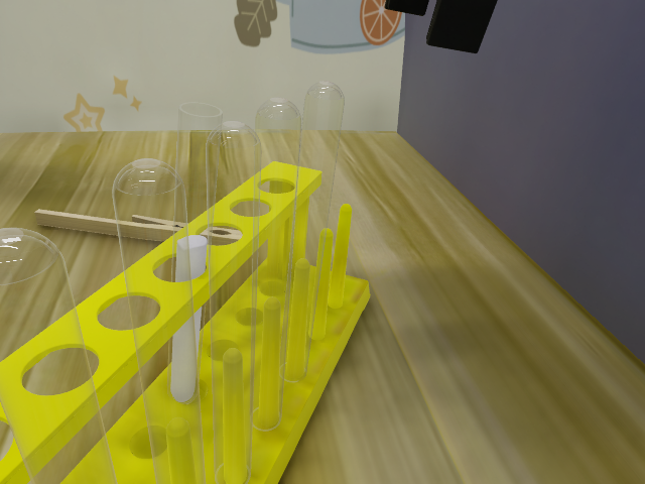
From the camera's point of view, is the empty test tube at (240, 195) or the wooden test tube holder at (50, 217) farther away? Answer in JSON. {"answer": "wooden test tube holder"}
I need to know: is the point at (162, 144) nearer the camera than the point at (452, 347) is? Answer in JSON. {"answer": false}
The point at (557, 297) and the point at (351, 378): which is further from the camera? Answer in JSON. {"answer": "point at (557, 297)"}
